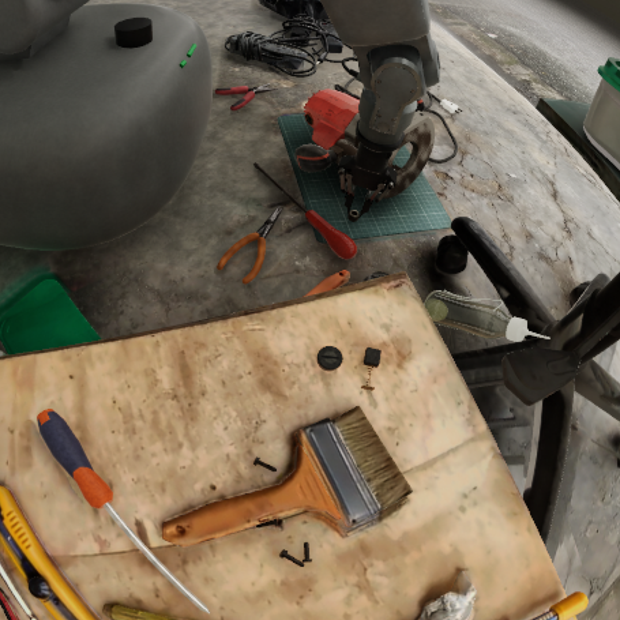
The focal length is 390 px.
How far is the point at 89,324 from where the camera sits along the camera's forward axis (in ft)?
1.683

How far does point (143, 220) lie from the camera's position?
538 mm

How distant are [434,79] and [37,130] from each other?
47.8cm

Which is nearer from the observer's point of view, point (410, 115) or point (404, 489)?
point (404, 489)

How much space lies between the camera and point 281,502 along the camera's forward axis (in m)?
0.284

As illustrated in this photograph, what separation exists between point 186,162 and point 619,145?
0.567 meters

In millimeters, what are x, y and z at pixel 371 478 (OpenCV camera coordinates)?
(49, 141, 306)

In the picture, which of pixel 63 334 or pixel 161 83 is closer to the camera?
pixel 161 83

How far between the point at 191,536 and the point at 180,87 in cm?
53.3

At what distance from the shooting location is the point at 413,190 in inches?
29.37

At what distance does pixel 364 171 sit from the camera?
555 mm

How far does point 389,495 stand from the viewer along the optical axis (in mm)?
300

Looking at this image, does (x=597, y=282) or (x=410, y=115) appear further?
(x=597, y=282)

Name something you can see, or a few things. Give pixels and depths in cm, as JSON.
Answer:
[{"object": "tangled black cord", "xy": [299, 38], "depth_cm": 95.4}, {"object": "clear bottle", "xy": [487, 320], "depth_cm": 49.7}, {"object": "wide orange paintbrush", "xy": [349, 469], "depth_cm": 30.3}]

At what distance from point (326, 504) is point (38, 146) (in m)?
0.476

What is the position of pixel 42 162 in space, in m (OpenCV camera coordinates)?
(-0.321, -0.157, 0.370)

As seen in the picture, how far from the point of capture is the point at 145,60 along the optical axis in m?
0.434

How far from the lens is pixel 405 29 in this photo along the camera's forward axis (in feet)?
0.970
